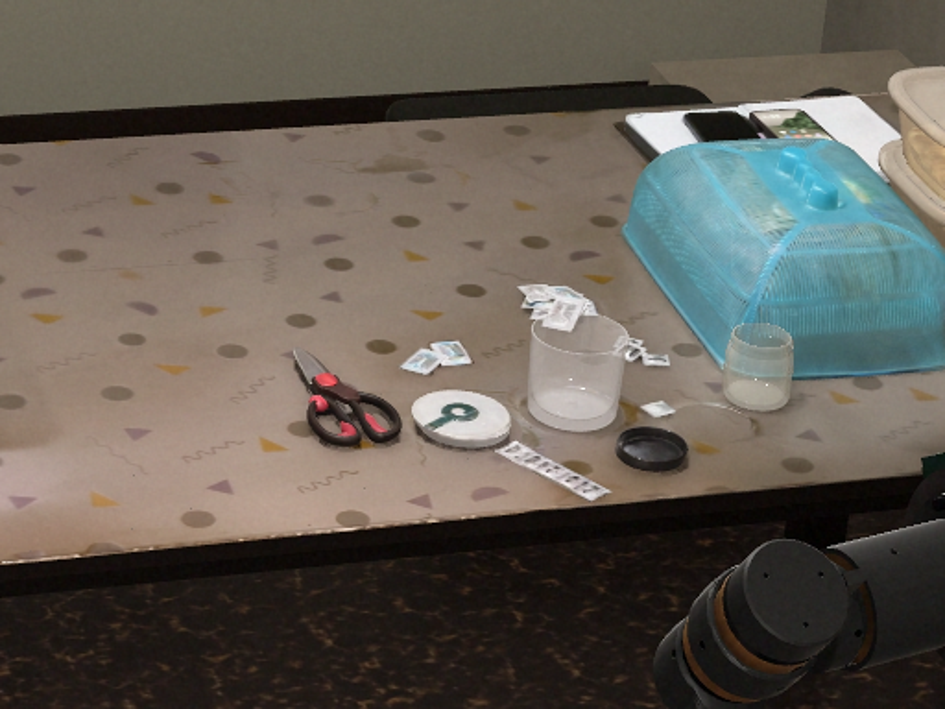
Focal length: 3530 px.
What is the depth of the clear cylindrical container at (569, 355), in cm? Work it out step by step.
True size: about 9.3 cm
Opposite edges: (529, 364), (621, 377)
Apparent size = sqrt((621 - 529)^2 + (377 - 364)^2) = 93 px
Depth = focal length * true size / apparent size = 3530 * 9.3 / 93 = 353.0 cm
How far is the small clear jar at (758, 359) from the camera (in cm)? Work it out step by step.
True size: about 9.4 cm
Opposite edges: (754, 409), (762, 323)
Apparent size = sqrt((762 - 754)^2 + (409 - 323)^2) = 86 px
Depth = focal length * true size / apparent size = 3530 * 9.4 / 86 = 385.8 cm
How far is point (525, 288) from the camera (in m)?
3.83
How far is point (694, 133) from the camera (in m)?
4.19
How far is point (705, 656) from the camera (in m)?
2.55
